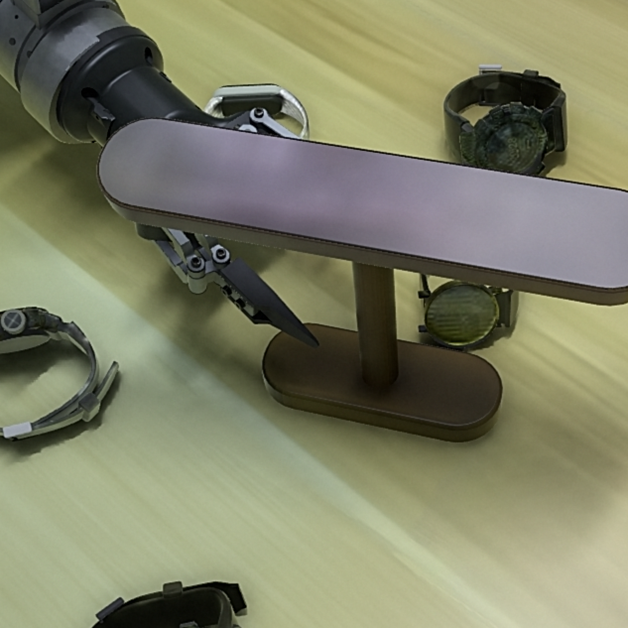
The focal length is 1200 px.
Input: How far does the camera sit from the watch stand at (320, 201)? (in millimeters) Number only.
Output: 513
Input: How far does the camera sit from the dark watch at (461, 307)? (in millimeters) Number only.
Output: 623
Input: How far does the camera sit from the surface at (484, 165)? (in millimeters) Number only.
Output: 690
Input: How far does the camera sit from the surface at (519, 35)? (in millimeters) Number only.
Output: 787
